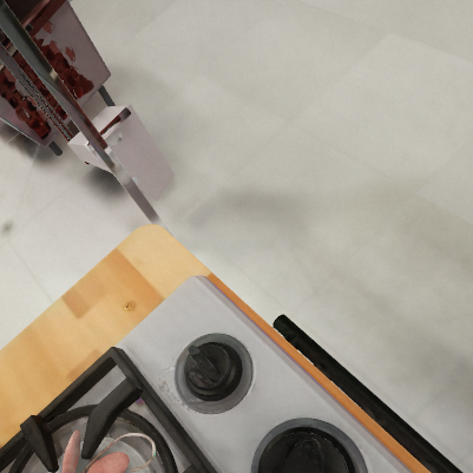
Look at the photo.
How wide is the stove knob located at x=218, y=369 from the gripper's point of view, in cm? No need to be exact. It's about 3 cm across.
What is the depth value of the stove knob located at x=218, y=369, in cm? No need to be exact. I'd estimate 23 cm.
